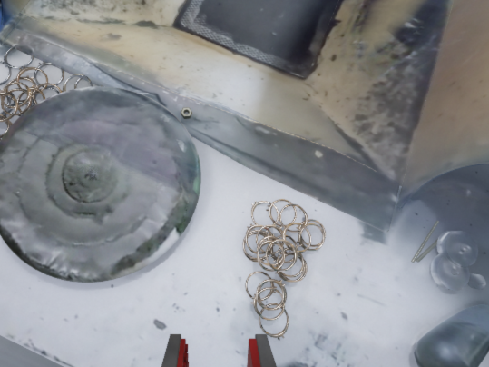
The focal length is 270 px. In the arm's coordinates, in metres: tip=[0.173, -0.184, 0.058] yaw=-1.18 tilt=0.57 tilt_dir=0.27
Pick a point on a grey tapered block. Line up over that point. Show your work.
Grey tapered block: at (457, 336)
Going straight down, the gripper lands at: (210, 324)
Gap right in the picture ~ 0.144 m
Gap up in the picture ~ -0.003 m
Picture right, in the arm's axes = (cos(yaw), sin(yaw)) = (cos(-1.18), sin(-1.18)) = (0.381, -0.925)
Picture up, in the arm's axes = (-sin(yaw), cos(yaw)) = (0.925, 0.381)
Move = gap right * picture right + gap up * picture up = 0.144 * (0.381, -0.925) + (-0.003) * (0.925, 0.381) = (0.052, -0.134) m
New position = tip + move = (0.173, -0.184) + (0.052, -0.134) = (0.225, -0.318) m
Distance to move = sqrt(0.052**2 + (-0.134)**2) = 0.144 m
Lined up to begin with (within 0.02 m)? 0.144 >= 0.02, so no
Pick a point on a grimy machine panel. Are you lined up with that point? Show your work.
Grimy machine panel: at (385, 106)
Going straight down, the gripper lands at: (210, 324)
Gap right in the picture ~ 0.149 m
Gap up in the picture ~ 0.164 m
Picture right, in the arm's axes = (cos(yaw), sin(yaw)) = (cos(-1.18), sin(-1.18)) = (0.381, -0.925)
Picture up, in the arm's axes = (-sin(yaw), cos(yaw)) = (0.925, 0.381)
Move = gap right * picture right + gap up * picture up = 0.149 * (0.381, -0.925) + 0.164 * (0.925, 0.381) = (0.208, -0.075) m
New position = tip + move = (0.173, -0.184) + (0.208, -0.075) = (0.381, -0.259) m
Distance to move = sqrt(0.208**2 + (-0.075)**2) = 0.221 m
Lined up (within 0.02 m)? 0.221 >= 0.02, so no
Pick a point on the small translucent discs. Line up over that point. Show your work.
Small translucent discs: at (457, 277)
Going straight down, the gripper lands at: (210, 324)
Gap right in the picture ~ 0.167 m
Gap up in the picture ~ 0.027 m
Picture right, in the arm's axes = (cos(yaw), sin(yaw)) = (cos(-1.18), sin(-1.18)) = (0.381, -0.925)
Picture up, in the arm's axes = (-sin(yaw), cos(yaw)) = (0.925, 0.381)
Move = gap right * picture right + gap up * picture up = 0.167 * (0.381, -0.925) + 0.027 * (0.925, 0.381) = (0.089, -0.144) m
New position = tip + move = (0.173, -0.184) + (0.089, -0.144) = (0.262, -0.328) m
Distance to move = sqrt(0.089**2 + (-0.144)**2) = 0.169 m
Lined up to begin with (within 0.02 m)? 0.169 >= 0.02, so no
